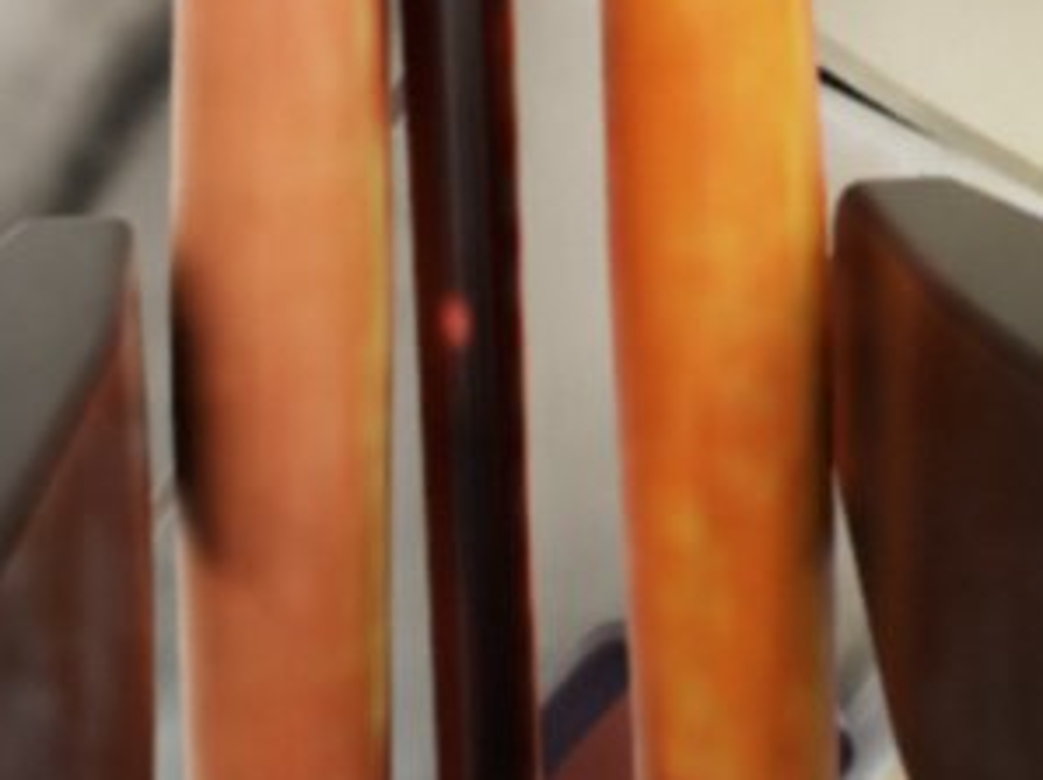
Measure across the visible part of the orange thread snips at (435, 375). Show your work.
True span ≈ 2.4 cm
Edges: (172, 379), (832, 369)
Span in pixels = √((832 − 172)² + (379 − 369)²) = 660 px
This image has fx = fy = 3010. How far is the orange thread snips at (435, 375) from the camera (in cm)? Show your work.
Distance = focal length × true span / span in pixels = 3010 × 2.4 / 660 = 10.9 cm
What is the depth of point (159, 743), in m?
0.16
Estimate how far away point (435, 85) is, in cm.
10.5
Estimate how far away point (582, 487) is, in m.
0.15
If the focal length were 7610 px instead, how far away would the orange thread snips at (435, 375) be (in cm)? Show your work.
Distance = focal length × true span / span in pixels = 7610 × 2.4 / 660 = 27.7 cm
